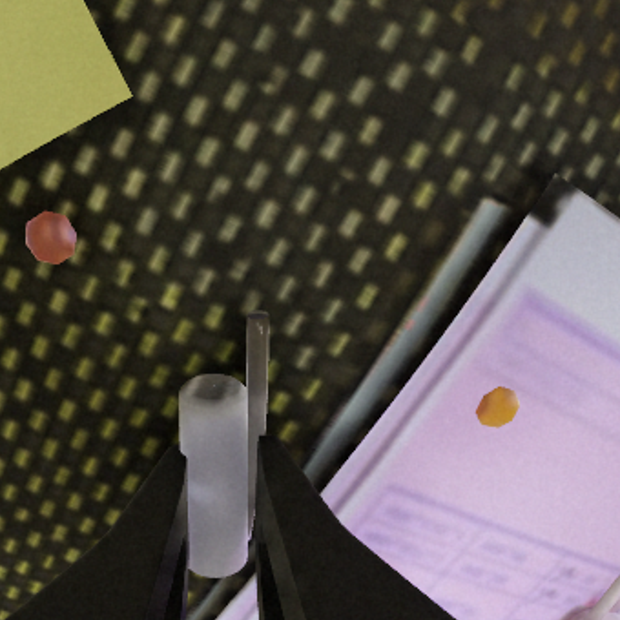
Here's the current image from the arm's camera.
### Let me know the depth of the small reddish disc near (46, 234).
9.5 cm.

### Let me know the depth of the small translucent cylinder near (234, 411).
10.0 cm.

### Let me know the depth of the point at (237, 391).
10.1 cm.

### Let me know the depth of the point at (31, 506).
11.7 cm.

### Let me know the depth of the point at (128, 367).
10.8 cm.

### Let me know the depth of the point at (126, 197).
9.7 cm.

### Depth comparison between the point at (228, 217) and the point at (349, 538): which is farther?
The point at (228, 217).

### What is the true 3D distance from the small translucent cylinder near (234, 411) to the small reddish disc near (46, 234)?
3.8 cm.

